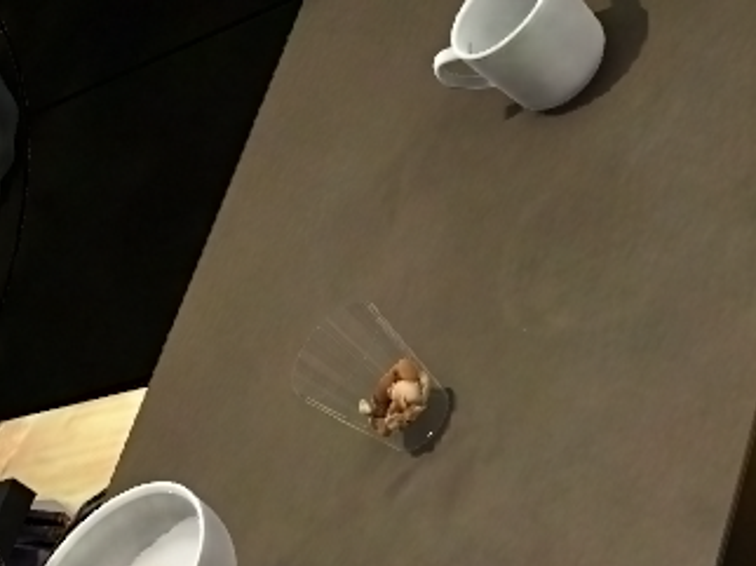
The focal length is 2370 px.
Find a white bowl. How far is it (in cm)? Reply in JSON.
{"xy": [153, 520], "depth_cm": 156.4}
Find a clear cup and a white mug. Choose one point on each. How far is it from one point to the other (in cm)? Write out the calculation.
Clear cup: pixel (358, 379), depth ~ 147.5 cm
White mug: pixel (515, 45), depth ~ 158.5 cm
Difference in the image plane ~ 25.1 cm
Depth difference = 158.5 - 147.5 = 11.0 cm
Straight-line distance = sqrt(difference in the image plane**2 + depth difference**2) = sqrt(25.1**2 + 11.0**2) = 27.4 cm
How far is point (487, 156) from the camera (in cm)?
167.2
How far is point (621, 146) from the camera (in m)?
1.564
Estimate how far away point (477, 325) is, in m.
1.566
